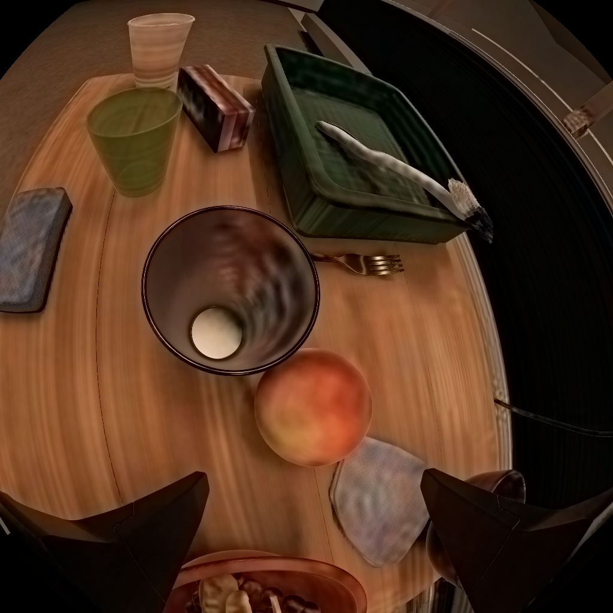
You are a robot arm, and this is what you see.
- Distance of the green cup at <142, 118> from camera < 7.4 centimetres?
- No
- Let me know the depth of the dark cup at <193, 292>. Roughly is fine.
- I'd estimate 16 centimetres.
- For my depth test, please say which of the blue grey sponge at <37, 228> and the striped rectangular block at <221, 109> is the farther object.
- The striped rectangular block sits farther back.
